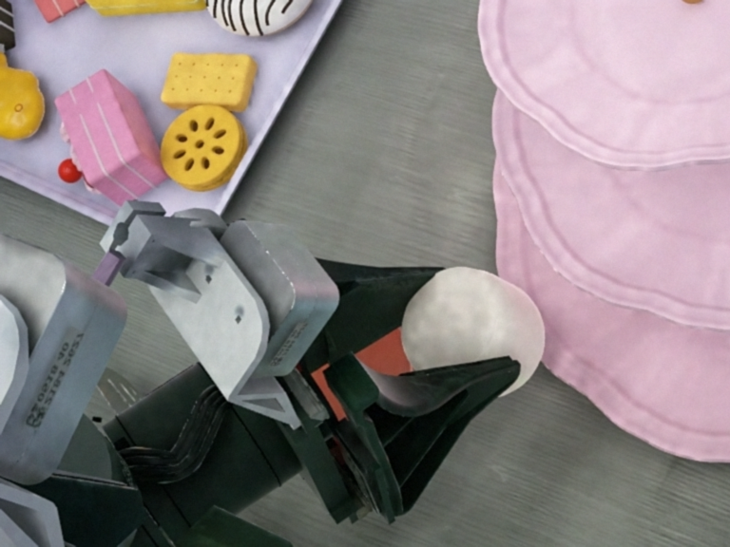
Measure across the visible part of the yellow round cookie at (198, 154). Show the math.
True span ≈ 4.8 cm
Edges: (181, 186), (225, 108)
Span in the image = √((225 - 181)² + (186 - 108)²) = 90 px
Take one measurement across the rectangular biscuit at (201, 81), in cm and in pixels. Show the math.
True span ≈ 5.0 cm
Edges: (165, 80), (253, 83)
Span in the image = √((253 - 165)² + (83 - 80)²) = 88 px
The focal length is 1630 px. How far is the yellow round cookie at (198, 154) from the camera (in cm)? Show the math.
Distance from the camera = focal length · true span / span in the image = 1630 · 4.8 / 90 = 86.9 cm
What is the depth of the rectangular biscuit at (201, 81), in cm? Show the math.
Distance from the camera = focal length · true span / span in the image = 1630 · 5.0 / 88 = 92.6 cm
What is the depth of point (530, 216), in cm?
68.0
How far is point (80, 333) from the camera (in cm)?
30.1
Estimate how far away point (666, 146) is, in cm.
56.7
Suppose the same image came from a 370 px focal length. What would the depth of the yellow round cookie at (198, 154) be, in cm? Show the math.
Distance from the camera = focal length · true span / span in the image = 370 · 4.8 / 90 = 19.7 cm
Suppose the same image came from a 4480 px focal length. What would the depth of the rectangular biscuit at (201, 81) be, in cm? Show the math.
Distance from the camera = focal length · true span / span in the image = 4480 · 5.0 / 88 = 254.5 cm
